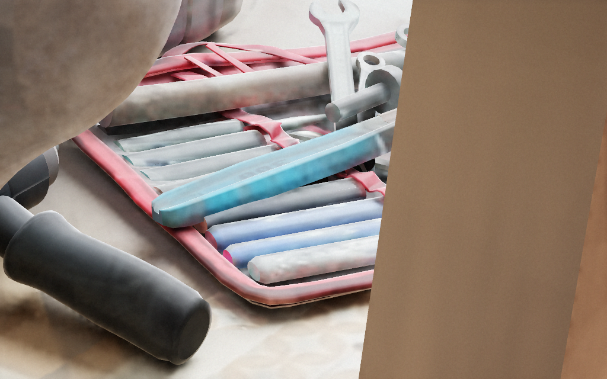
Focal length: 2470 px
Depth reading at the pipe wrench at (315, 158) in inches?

Somewhere near 51.4 in.

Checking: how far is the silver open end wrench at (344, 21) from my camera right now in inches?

57.3 in or so.

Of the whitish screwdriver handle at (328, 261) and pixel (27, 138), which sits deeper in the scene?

I think the whitish screwdriver handle at (328, 261).

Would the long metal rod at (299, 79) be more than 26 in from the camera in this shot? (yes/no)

Yes

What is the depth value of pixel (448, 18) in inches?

About 21.6 in.

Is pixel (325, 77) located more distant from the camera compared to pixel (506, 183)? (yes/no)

Yes

